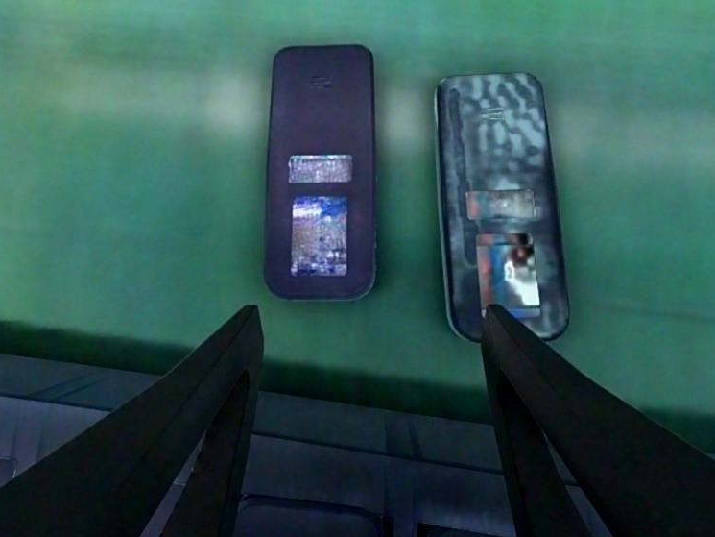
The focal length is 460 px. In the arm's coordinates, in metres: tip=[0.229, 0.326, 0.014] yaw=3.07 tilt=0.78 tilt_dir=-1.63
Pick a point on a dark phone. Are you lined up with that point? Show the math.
Dark phone: pixel (476, 179)
Spot straight below the gripper: (373, 319)
Error right in the picture ≈ 0.044 m
Error up in the picture ≈ 0.058 m
Picture right, in the arm's axes = (cos(yaw), sin(yaw)) = (cos(3.07), sin(3.07)) = (-0.997, 0.072)
Picture up, in the arm's axes = (-sin(yaw), cos(yaw)) = (-0.072, -0.997)
Move = error right × picture right + error up × picture up = 0.044 × (-0.997, 0.072) + 0.058 × (-0.072, -0.997) = (-0.048, -0.055) m
Target = tip + move = (0.229, 0.326) + (-0.048, -0.055) = (0.181, 0.271) m
Distance to move = √((-0.048)² + (-0.055)²) = 0.073 m
Lined up (within 0.02 m)? 0.073 ≥ 0.02, so no
